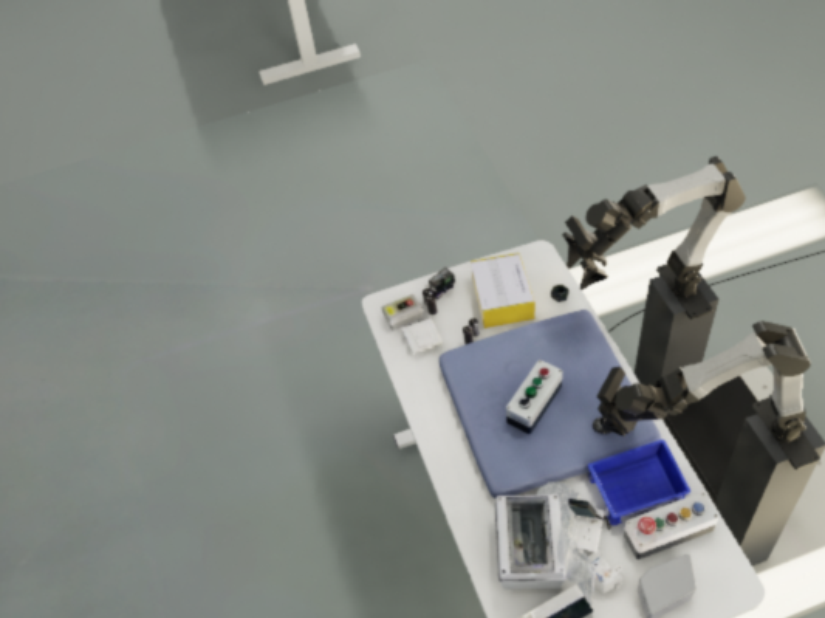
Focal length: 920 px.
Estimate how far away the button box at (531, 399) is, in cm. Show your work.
Real span ≈ 18.3 cm
Edges: (514, 427), (553, 367)
Span in the image = √((553 − 514)² + (427 − 367)²) = 72 px
Distance from the camera = focal length × real span / span in the image = 920 × 18.3 / 72 = 233.8 cm
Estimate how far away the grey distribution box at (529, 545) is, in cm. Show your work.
Real span ≈ 20.5 cm
Edges: (527, 495), (532, 588)
Span in the image = √((532 − 527)² + (588 − 495)²) = 93 px
Distance from the camera = focal length × real span / span in the image = 920 × 20.5 / 93 = 202.8 cm
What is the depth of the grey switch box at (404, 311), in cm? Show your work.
Real span ≈ 10.7 cm
Edges: (385, 319), (420, 305)
Span in the image = √((420 − 385)² + (319 − 305)²) = 38 px
Distance from the camera = focal length × real span / span in the image = 920 × 10.7 / 38 = 259.1 cm
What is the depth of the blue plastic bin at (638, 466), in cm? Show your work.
Real span ≈ 20.3 cm
Edges: (600, 495), (677, 464)
Span in the image = √((677 − 600)² + (495 − 464)²) = 83 px
Distance from the camera = focal length × real span / span in the image = 920 × 20.3 / 83 = 225.0 cm
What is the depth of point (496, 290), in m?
2.54
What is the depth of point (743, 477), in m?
2.44
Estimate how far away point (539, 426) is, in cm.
229.5
